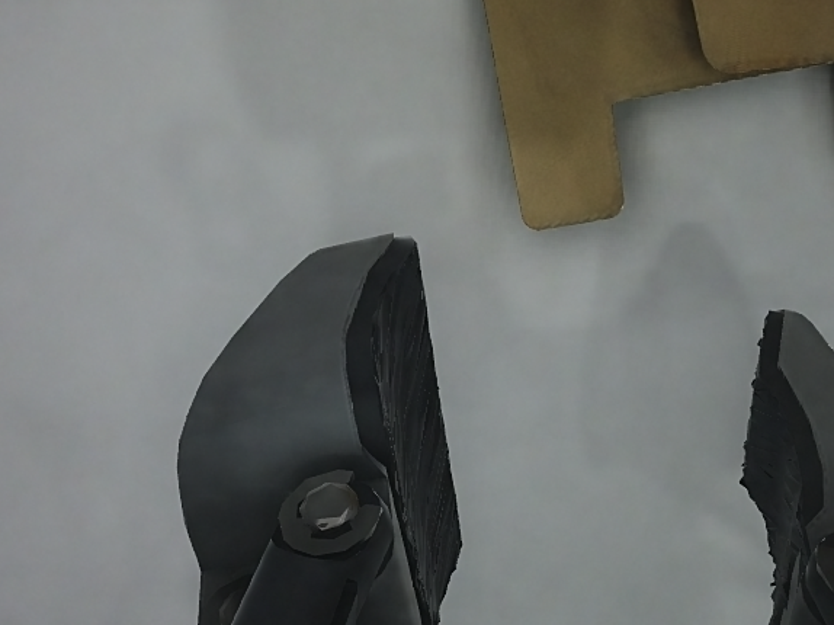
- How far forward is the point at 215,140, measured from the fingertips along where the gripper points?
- 53 mm
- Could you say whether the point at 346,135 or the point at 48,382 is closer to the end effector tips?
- the point at 346,135
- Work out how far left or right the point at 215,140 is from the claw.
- left: 72 mm
